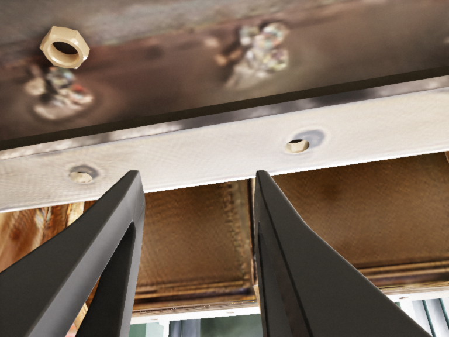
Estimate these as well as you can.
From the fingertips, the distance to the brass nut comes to 3.8 inches.
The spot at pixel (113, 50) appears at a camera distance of 6.9 inches.
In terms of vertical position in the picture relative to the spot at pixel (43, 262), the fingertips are further up.
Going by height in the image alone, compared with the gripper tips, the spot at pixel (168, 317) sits lower.
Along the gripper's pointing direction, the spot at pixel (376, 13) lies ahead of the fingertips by 3.1 inches.
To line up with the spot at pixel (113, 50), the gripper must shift left.
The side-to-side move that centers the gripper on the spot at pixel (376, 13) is 2.8 inches to the right.
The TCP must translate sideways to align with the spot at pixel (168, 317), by 2.2 inches to the left.
